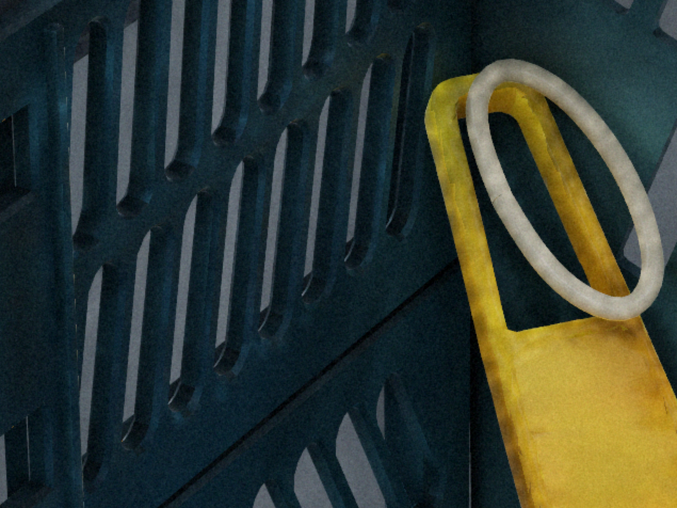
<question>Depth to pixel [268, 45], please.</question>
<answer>roughly 54 centimeters</answer>
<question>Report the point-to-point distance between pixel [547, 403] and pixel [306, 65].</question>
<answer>roughly 4 centimeters</answer>
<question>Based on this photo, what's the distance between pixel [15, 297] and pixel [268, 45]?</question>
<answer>roughly 10 centimeters</answer>
